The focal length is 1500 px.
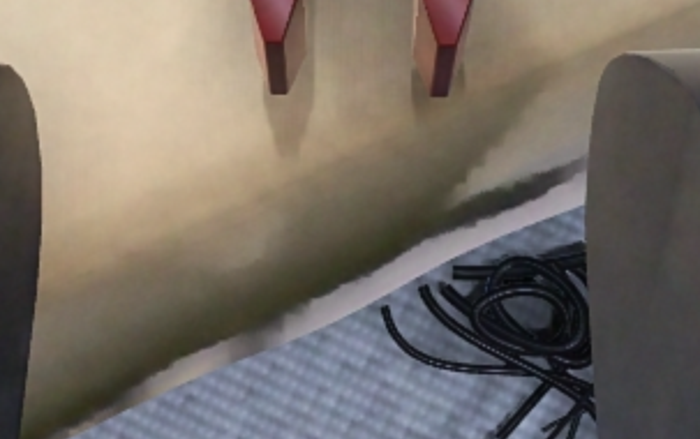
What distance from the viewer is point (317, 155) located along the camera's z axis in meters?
0.156

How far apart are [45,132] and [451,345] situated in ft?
2.359

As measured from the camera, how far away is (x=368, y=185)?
0.173 metres

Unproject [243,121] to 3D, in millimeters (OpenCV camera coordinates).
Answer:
(-11, -10, 155)

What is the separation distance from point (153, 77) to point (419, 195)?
5.3 centimetres

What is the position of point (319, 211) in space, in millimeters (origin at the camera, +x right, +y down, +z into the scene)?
(-3, -1, 175)

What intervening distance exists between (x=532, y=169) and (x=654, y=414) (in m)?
0.137

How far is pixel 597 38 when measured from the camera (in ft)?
0.520

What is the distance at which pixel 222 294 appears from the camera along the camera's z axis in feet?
0.677

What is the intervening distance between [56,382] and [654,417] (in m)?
0.146

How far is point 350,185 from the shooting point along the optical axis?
16.9cm

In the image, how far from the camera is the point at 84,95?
0.510 ft

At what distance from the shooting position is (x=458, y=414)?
2.813 feet

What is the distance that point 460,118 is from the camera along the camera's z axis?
0.530 ft

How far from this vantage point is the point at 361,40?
15.5 cm

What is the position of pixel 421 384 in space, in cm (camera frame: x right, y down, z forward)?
(4.1, 9.3, 86.0)
